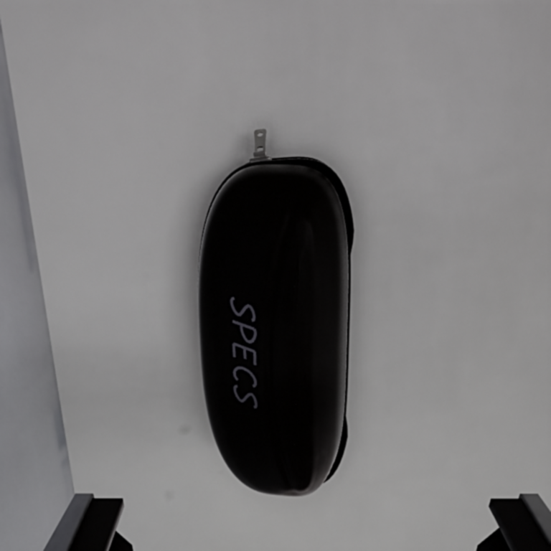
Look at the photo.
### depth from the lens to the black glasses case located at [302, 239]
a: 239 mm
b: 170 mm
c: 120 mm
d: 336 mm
b

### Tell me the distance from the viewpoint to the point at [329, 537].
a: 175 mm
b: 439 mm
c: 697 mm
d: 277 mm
d

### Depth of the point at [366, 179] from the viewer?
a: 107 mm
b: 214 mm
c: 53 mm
b

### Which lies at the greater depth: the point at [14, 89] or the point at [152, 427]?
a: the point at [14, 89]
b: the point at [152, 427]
b

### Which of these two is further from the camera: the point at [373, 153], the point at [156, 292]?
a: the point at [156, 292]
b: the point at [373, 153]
a

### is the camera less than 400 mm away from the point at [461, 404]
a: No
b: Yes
b

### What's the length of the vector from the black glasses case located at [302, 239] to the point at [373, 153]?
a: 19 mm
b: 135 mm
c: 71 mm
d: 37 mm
c

